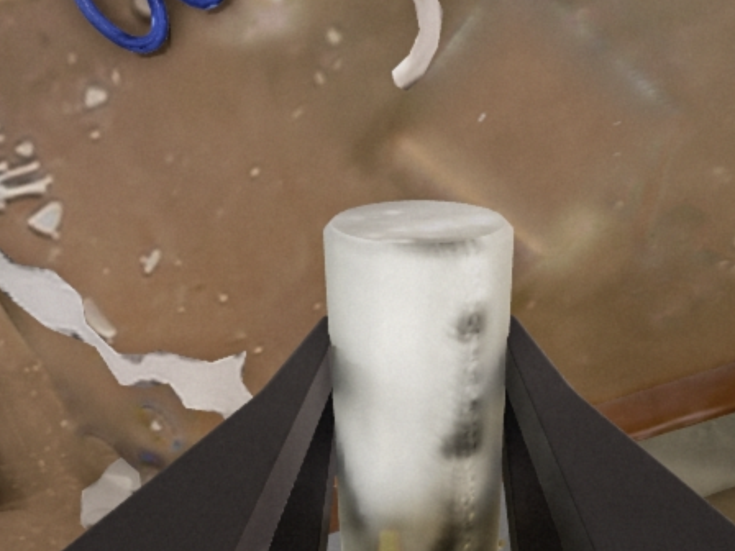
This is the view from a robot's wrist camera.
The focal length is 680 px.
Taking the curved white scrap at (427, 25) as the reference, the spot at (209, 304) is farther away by 41 mm.
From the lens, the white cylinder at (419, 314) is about 109 mm away.
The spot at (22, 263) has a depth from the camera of 263 mm.
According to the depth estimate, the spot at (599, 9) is 215 mm from the camera.
